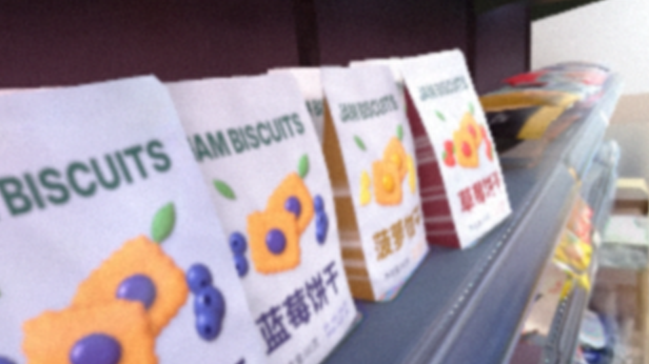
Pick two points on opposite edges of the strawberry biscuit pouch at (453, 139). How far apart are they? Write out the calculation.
Actual size ≈ 15.0 cm
Edge pixels: (439, 53), (471, 244)
Size in pixels = √((471 − 439)² + (244 − 53)²) = 194 px
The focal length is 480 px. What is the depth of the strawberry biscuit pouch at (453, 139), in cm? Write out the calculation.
Distance = focal length × actual size ÷ size in pixels = 480 × 15.0 ÷ 194 = 37.1 cm
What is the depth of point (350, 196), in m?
0.272
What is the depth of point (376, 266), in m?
0.288
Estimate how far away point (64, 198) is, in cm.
13.8
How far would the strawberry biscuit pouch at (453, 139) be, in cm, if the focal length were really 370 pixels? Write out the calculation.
Distance = focal length × actual size ÷ size in pixels = 370 × 15.0 ÷ 194 = 28.6 cm
